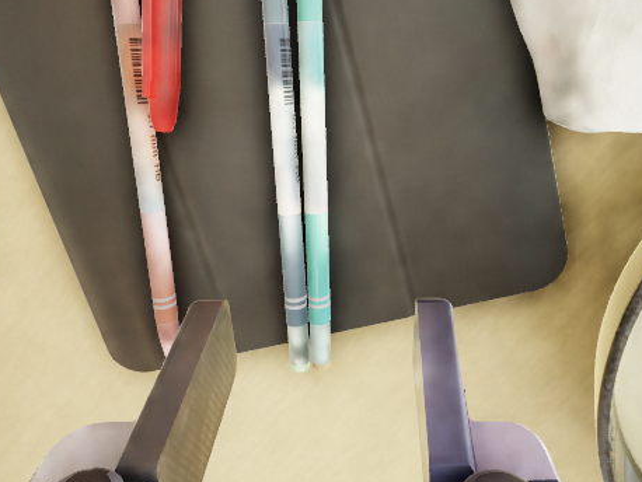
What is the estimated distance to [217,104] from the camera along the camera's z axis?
0.569ft

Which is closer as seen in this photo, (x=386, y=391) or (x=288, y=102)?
(x=288, y=102)

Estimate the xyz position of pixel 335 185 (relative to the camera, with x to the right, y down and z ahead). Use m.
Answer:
(0.006, -0.021, 0.179)

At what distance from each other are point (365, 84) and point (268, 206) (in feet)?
0.19

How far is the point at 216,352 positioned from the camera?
10.0 cm

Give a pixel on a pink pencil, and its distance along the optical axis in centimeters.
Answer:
[159,233], 18.7 centimeters

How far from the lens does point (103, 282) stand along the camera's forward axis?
20.5 cm

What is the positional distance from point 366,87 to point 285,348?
0.12 metres

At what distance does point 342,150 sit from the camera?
0.17m

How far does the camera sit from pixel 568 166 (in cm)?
17.7

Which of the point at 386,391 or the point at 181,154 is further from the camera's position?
the point at 386,391

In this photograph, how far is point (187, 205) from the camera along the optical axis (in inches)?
7.44

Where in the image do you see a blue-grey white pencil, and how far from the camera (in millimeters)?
[290, 223], 178 millimeters

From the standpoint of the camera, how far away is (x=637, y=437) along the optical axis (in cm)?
18.2

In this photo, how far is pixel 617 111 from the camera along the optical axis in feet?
0.42

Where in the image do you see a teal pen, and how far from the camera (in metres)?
[316, 279], 0.184 metres

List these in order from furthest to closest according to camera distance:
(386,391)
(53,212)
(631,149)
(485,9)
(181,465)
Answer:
(386,391)
(53,212)
(631,149)
(485,9)
(181,465)

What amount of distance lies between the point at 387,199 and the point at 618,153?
0.09 m

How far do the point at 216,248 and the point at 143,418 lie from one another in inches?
4.57

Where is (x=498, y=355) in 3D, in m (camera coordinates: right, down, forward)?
(0.078, 0.049, 0.209)
